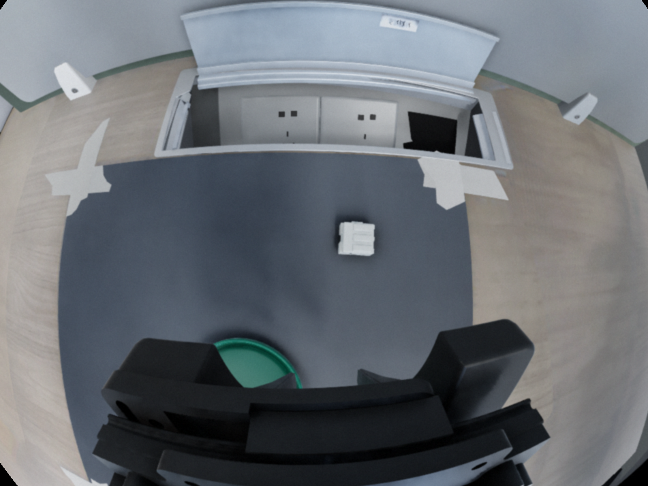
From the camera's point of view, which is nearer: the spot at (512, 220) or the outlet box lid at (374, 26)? The outlet box lid at (374, 26)
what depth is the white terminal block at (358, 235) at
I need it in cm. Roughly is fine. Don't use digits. Twenty centimetres
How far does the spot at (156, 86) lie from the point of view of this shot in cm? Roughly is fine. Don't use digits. Twenty-three centimetres
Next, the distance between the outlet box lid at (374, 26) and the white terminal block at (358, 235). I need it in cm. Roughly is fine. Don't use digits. Nineteen centimetres
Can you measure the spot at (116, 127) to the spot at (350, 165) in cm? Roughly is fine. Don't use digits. Twenty-six centimetres
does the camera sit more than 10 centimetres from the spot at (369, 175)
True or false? True
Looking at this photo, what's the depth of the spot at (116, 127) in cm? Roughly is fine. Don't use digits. Twenty-two centimetres
